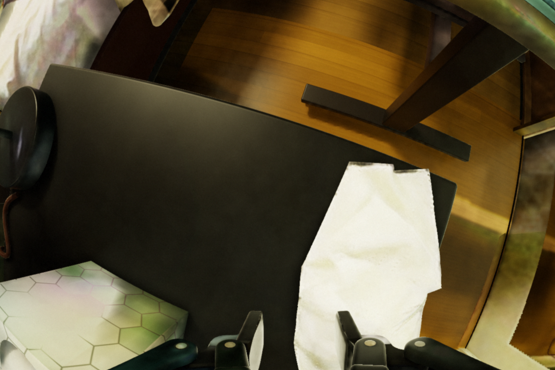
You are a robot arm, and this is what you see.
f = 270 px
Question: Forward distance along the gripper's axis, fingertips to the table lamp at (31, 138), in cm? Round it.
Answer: 3

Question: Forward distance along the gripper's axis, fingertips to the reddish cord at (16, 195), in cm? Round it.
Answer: 5

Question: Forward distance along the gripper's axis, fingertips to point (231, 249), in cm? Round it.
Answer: 6

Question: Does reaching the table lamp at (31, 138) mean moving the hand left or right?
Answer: left

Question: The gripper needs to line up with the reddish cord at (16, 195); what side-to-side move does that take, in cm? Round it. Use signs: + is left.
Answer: 33

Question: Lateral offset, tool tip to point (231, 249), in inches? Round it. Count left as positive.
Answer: 2

